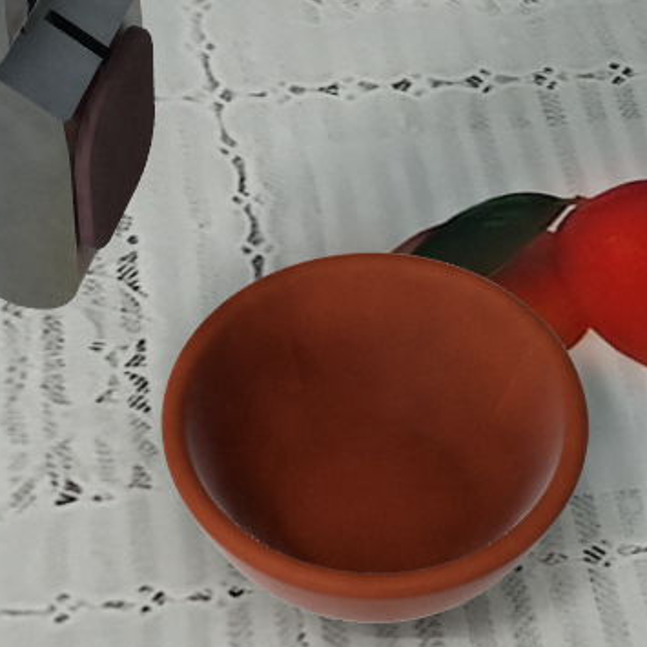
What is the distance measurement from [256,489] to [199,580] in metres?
0.020

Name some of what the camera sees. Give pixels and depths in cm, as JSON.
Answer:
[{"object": "small reddish-brown bowl", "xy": [372, 460], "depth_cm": 37.9}]

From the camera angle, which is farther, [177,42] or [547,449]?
[177,42]

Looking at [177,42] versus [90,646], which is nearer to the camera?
[90,646]

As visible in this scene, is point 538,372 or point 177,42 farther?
point 177,42

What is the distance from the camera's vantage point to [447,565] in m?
0.329

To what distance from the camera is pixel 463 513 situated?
370 millimetres

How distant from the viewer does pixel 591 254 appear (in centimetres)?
41.6

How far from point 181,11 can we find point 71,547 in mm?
147

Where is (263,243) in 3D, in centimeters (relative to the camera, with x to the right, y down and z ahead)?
(-1.2, -1.7, 41.9)

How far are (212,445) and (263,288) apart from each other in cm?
3.0

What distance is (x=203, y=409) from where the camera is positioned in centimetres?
36.0

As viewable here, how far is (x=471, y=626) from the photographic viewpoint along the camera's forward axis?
0.360 m

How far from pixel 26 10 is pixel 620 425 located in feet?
0.508

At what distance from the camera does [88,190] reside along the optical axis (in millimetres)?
308

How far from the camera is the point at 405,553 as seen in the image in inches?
14.38

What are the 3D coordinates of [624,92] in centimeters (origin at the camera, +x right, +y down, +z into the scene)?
(6.6, -5.1, 44.7)

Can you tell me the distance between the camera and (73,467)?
1.256 feet
